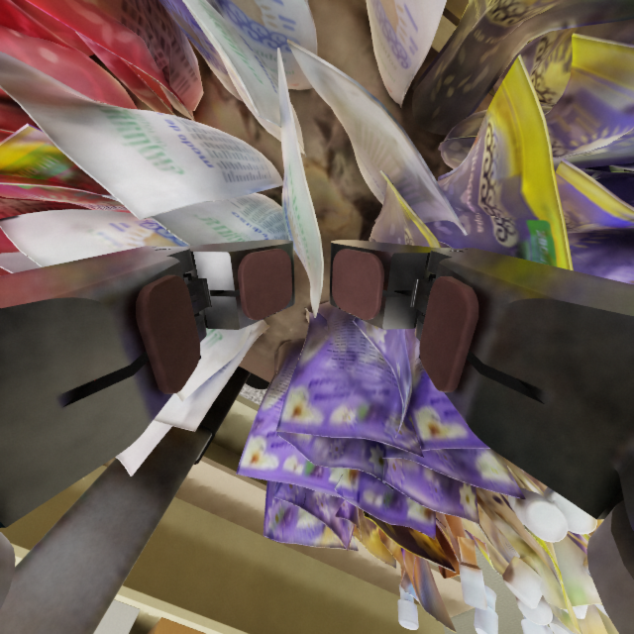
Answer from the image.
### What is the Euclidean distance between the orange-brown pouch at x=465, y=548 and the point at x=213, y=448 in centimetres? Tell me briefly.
Somewhere around 176.4 centimetres.

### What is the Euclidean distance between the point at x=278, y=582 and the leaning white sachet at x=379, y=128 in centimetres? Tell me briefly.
Somewhere around 187.1 centimetres.

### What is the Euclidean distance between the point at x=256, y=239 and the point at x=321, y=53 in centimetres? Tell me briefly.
Somewhere around 20.2 centimetres.

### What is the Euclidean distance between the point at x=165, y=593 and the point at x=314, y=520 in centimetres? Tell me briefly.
Somewhere around 142.8 centimetres.

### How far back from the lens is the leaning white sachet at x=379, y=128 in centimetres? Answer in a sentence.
It's about 12.5 centimetres away.

